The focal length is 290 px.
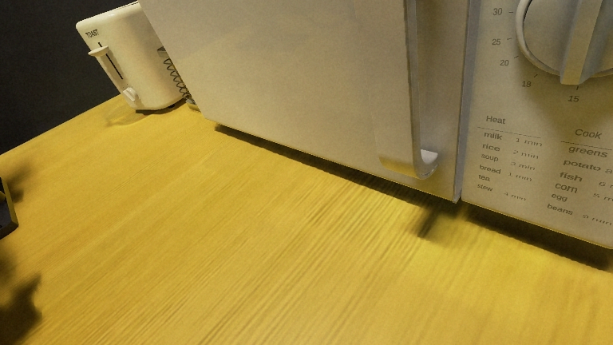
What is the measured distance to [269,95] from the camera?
10.30 inches

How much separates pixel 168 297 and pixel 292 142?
169mm

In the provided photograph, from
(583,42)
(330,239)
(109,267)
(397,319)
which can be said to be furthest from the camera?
(109,267)

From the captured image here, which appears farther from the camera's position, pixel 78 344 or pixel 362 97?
pixel 78 344

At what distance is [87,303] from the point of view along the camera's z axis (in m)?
0.24

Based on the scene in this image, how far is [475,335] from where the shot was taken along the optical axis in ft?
0.51

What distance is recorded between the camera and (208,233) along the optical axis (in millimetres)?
265

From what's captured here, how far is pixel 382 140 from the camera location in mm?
153

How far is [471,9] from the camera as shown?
123 mm

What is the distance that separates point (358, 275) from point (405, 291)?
3.1 centimetres

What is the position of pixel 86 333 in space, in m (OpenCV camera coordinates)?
(-0.164, 0.120, 0.218)

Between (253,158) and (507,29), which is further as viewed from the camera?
(253,158)

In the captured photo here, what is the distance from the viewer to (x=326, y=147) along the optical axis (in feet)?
0.83

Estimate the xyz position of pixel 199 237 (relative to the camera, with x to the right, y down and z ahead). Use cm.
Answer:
(-9.7, 5.9, 26.5)

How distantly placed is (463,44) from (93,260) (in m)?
0.34

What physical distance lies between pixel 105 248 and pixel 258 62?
23.2cm

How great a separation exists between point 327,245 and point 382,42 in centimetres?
15.1

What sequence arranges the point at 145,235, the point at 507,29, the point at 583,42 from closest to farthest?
the point at 583,42
the point at 507,29
the point at 145,235

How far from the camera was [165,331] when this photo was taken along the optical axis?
20.2cm

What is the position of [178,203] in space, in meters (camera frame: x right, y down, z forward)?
(-0.137, 0.033, 0.312)

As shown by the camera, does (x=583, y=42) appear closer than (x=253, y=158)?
Yes

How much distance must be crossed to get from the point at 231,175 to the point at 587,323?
29.8 centimetres

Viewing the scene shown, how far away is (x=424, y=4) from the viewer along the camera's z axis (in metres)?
0.13
